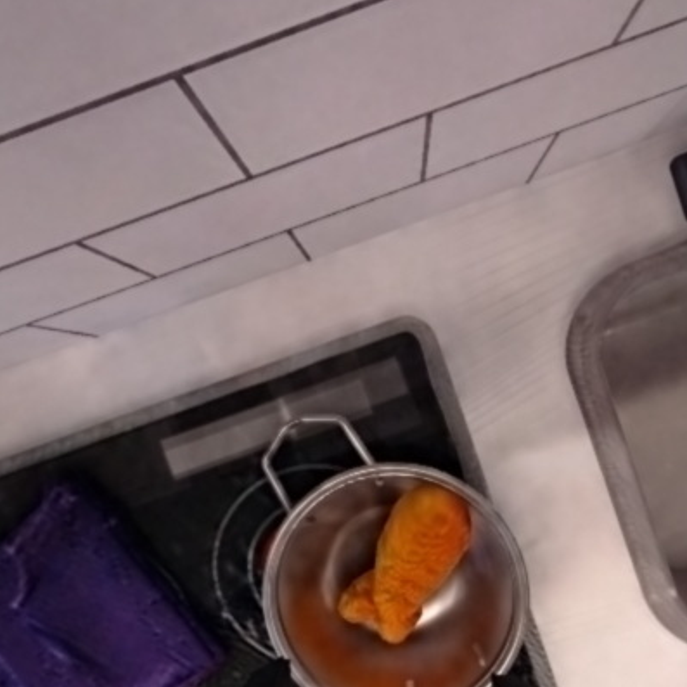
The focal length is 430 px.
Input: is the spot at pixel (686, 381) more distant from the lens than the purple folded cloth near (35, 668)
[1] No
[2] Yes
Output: [2] Yes
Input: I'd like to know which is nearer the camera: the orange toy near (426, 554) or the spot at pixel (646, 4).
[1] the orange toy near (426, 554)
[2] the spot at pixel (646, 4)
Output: [2] the spot at pixel (646, 4)
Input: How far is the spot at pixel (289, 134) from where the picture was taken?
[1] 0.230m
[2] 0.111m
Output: [2] 0.111m
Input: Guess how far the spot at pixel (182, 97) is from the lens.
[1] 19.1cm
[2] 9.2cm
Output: [2] 9.2cm
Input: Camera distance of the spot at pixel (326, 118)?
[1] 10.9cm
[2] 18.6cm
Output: [1] 10.9cm
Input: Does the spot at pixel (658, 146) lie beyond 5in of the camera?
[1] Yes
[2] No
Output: [1] Yes
